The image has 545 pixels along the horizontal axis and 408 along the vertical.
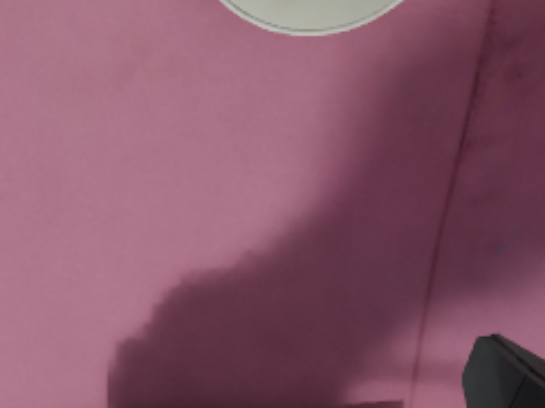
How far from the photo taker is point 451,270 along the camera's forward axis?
0.48 meters

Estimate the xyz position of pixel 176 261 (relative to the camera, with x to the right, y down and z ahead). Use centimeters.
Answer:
(-4.2, 2.5, 45.0)

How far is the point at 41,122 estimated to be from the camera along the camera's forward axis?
1.349 feet

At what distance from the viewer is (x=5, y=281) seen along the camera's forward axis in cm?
43.8

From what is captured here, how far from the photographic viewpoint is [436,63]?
0.44 metres

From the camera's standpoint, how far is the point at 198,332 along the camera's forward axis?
0.47 meters

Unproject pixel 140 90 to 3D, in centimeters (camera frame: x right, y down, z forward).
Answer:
(-5.3, -4.5, 41.3)

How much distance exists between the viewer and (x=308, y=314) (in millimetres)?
475

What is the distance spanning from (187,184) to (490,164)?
0.13m

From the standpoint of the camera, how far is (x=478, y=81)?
448mm

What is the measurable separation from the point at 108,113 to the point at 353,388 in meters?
0.18

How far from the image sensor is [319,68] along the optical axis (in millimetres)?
425

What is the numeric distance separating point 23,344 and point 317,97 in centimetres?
16.6

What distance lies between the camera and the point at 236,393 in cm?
48.4

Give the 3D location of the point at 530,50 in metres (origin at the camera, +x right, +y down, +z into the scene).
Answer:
(0.106, -0.064, 0.448)
